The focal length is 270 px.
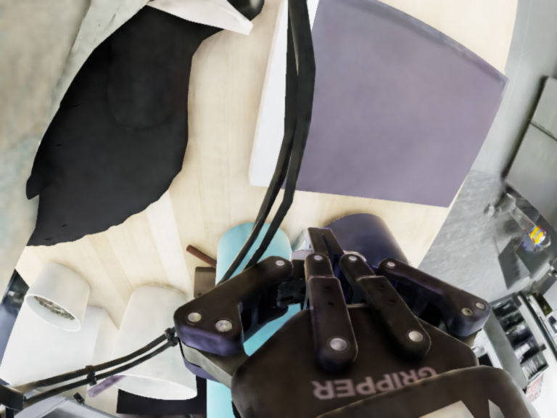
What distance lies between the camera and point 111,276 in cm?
27.1

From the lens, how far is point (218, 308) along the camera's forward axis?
8.3cm

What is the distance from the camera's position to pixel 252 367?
0.065 m

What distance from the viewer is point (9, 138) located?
0.066 m

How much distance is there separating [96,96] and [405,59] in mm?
207

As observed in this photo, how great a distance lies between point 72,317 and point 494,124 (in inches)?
86.11

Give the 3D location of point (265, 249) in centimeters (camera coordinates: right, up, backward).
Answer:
(-0.6, -1.7, -11.2)

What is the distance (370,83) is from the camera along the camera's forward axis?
15.7 centimetres

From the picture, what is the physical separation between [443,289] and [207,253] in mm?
222

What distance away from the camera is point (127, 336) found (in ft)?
0.719

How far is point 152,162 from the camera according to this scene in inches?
6.83

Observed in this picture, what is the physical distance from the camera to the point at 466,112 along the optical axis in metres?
0.176

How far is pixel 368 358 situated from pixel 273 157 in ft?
0.476

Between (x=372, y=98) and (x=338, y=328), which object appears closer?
(x=338, y=328)

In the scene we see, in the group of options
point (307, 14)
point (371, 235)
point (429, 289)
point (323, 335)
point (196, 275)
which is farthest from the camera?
point (196, 275)

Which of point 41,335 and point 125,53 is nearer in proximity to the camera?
point 125,53

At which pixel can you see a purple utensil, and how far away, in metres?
(106,382), 0.183 metres

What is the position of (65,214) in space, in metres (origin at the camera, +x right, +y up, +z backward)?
(-0.192, -0.005, -0.187)

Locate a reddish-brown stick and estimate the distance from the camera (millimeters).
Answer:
(201,255), 256 millimeters
